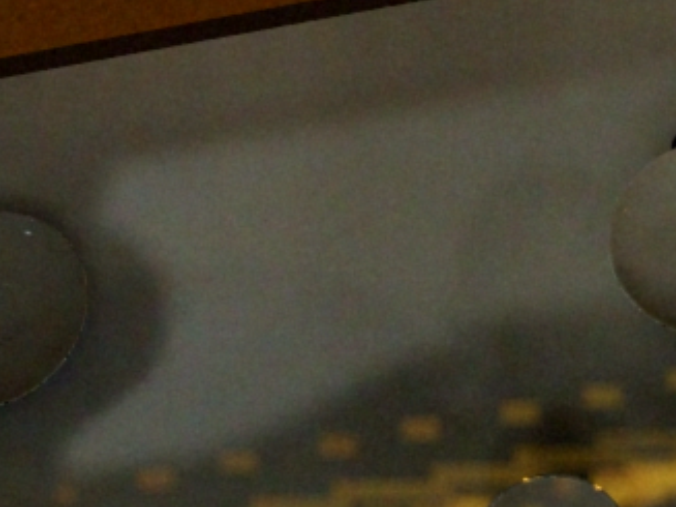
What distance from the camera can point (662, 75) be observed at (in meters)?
1.43

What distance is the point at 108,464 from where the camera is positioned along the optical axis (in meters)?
1.37

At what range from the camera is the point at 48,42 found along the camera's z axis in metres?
0.87

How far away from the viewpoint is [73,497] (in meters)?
1.37

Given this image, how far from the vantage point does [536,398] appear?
1.34m

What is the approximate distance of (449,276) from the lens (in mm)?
1389

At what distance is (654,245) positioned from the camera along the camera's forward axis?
1.31 meters

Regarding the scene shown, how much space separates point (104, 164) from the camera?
1.47m

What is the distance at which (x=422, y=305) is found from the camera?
4.538 feet
